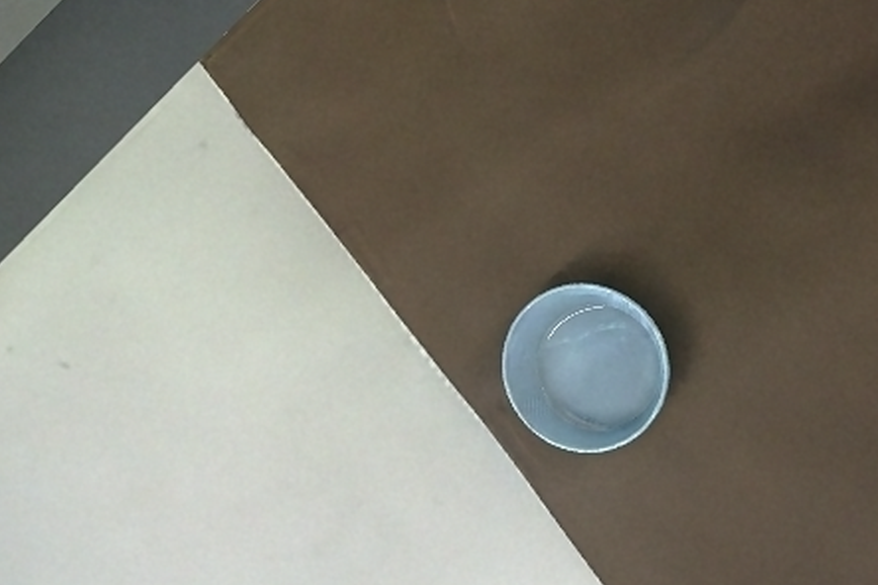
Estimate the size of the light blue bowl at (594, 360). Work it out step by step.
True span ≈ 12.1 cm
Edge pixels: (524, 306), (646, 428)
Span in the image = √((646 - 524)² + (428 - 306)²) = 173 px
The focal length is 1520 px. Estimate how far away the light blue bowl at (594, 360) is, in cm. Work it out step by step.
Depth = focal length · true span / span in the image = 1520 · 12.1 / 173 = 106.3 cm
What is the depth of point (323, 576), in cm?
122.1
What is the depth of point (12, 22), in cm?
227.6
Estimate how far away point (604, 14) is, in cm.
117.4
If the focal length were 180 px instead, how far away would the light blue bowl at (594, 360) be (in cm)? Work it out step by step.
Depth = focal length · true span / span in the image = 180 · 12.1 / 173 = 12.6 cm
